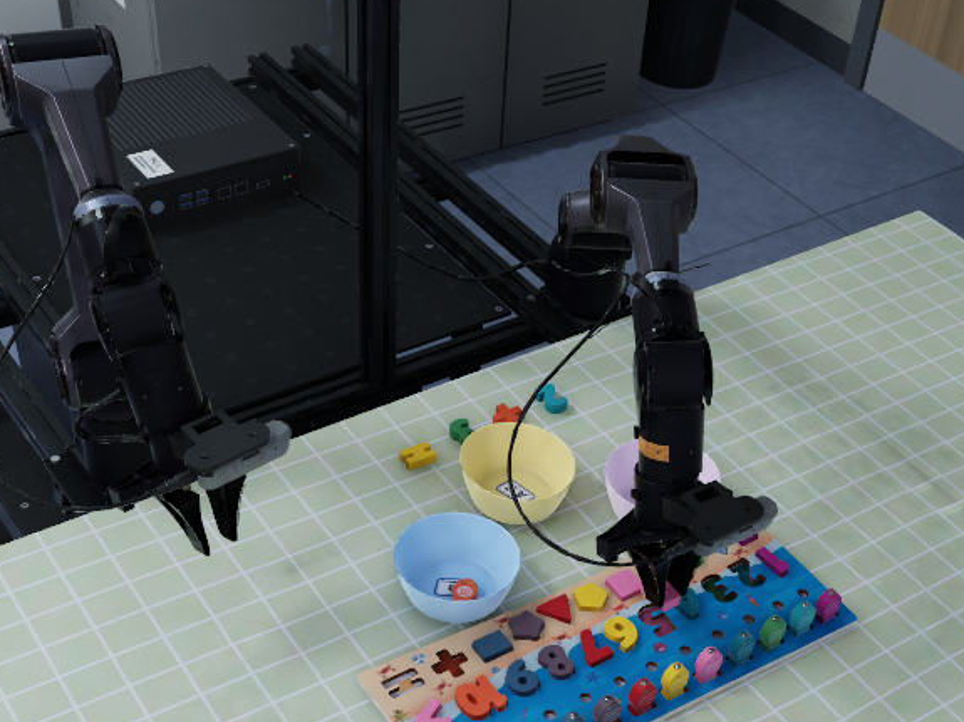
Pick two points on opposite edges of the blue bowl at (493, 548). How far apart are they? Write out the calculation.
Actual size ≈ 11.6 cm
Opposite edges: (396, 567), (519, 567)
Size in pixels = 519 - 396 = 123 px
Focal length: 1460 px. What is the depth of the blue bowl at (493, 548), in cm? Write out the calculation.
Distance = focal length · actual size / size in pixels = 1460 · 11.6 / 123 = 137.7 cm
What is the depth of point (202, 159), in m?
1.865
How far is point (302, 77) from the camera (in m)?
2.220
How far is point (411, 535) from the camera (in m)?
1.396
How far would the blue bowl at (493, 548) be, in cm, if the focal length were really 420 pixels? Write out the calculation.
Distance = focal length · actual size / size in pixels = 420 · 11.6 / 123 = 39.6 cm
